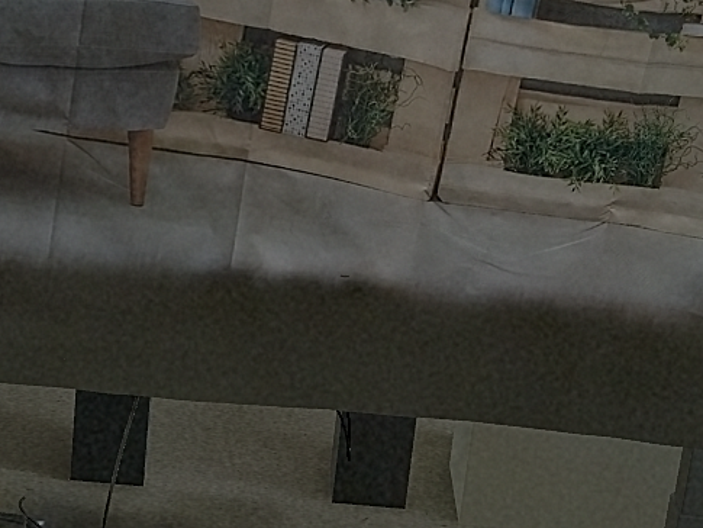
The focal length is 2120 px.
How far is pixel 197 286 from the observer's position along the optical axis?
2803 millimetres

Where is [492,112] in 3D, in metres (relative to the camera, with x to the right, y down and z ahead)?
(0.179, -0.193, 2.713)

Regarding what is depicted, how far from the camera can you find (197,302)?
2.812 meters

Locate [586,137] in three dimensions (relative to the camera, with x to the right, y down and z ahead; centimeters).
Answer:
(30.0, -16.3, 273.2)

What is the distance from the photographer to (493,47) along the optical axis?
266.9 cm

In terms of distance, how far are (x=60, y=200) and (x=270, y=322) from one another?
1.071 feet

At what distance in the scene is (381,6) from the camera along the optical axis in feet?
8.774

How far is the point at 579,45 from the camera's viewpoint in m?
2.667

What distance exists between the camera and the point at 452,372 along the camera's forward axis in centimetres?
286.4

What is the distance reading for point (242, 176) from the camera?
2778 mm

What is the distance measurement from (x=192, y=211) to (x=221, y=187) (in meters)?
0.049

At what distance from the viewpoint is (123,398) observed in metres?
3.950

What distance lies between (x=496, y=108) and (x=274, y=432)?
67.25 inches

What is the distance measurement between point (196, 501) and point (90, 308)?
4.104ft

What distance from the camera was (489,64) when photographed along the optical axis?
8.796 ft

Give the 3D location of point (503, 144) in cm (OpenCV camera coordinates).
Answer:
(19.5, -15.4, 273.1)
